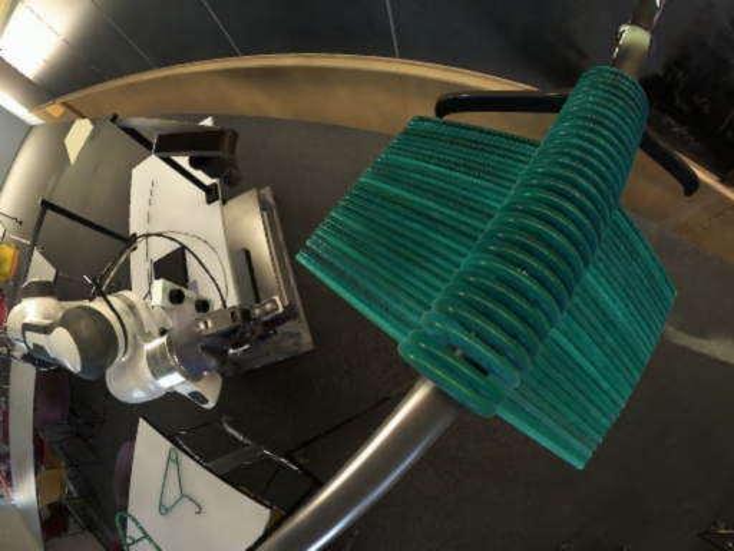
[request] Give the depth of the spot at pixel (640, 45) relative to the camera. Report lengths in centimetres. Answer in JSON.
[reply] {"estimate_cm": 15.0}
[request] Give the depth of the teal hanger at (427, 369) relative to the camera. Report lengths in centimetres. Answer in JSON.
[reply] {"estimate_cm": 12.9}
[request] Give the depth of the spot at pixel (653, 292) relative to the camera. Report lengths in centimetres. Answer in JSON.
[reply] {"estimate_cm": 25.0}
